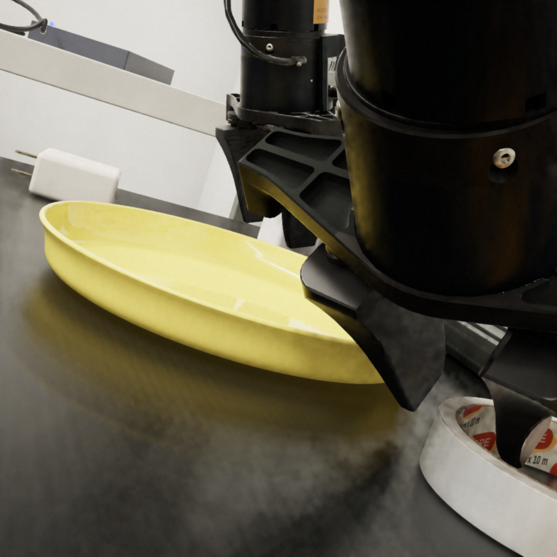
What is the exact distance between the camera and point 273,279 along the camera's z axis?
1.462 ft

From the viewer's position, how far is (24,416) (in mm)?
201

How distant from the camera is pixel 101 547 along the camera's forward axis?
0.516ft

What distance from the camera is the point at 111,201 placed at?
0.505 meters

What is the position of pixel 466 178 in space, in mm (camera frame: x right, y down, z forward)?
(39, -21, 167)

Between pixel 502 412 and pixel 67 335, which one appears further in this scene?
pixel 67 335

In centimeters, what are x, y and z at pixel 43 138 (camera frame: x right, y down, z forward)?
(-53.0, -31.5, 183.1)

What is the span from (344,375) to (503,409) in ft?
0.262

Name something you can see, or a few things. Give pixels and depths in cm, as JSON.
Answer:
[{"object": "yellow plate", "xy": [173, 257], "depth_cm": 42.3}, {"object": "white power adapter", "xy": [61, 184], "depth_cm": 49.6}]

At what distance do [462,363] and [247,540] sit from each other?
0.877 ft

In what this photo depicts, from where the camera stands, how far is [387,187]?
179mm

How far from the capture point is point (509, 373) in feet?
0.669

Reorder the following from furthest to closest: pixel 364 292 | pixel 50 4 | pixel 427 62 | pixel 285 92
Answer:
pixel 50 4
pixel 285 92
pixel 364 292
pixel 427 62

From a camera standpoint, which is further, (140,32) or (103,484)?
(140,32)

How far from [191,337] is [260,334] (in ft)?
0.080

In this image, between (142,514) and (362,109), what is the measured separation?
0.098 m

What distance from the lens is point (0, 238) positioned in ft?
1.209

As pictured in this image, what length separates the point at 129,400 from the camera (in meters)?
0.233
